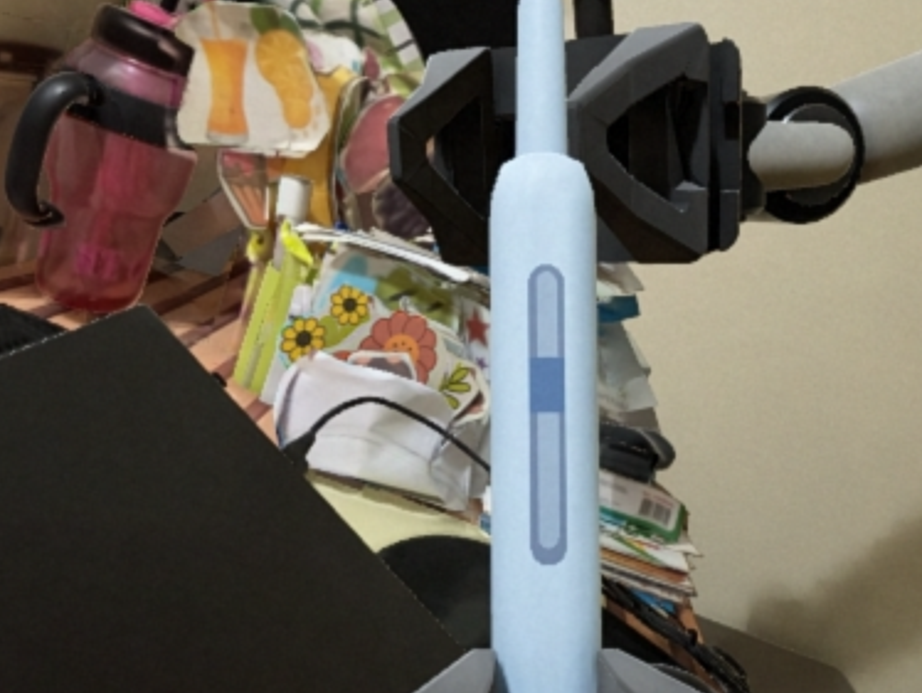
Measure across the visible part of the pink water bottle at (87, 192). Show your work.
True size ≈ 17.4 cm
Opposite edges: (47, 295), (139, 61)
Size in the image = √((139 − 47)² + (295 − 61)²) = 251 px
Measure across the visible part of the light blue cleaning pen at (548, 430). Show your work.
True size ≈ 1.2 cm
Opposite edges: (490, 430), (598, 430)
Size in the image = 598 − 490 = 108 px
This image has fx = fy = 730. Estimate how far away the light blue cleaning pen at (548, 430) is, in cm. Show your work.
Depth = focal length × true size / size in the image = 730 × 1.2 / 108 = 8.1 cm
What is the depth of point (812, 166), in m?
0.319
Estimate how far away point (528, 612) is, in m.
0.076
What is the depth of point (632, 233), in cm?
19.2
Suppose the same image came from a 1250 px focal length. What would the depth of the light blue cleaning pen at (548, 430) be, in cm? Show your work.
Depth = focal length × true size / size in the image = 1250 × 1.2 / 108 = 13.9 cm
